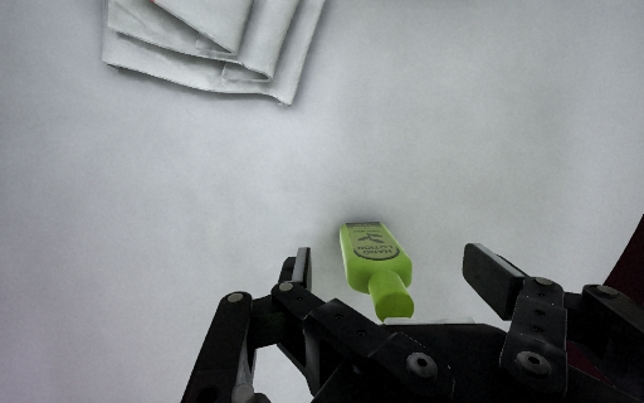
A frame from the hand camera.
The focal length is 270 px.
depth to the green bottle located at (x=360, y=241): 8 inches
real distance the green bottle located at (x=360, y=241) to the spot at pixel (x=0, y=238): 13 inches
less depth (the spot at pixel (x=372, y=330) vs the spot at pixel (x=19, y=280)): the spot at pixel (x=372, y=330)
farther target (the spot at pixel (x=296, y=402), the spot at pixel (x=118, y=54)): the spot at pixel (x=296, y=402)
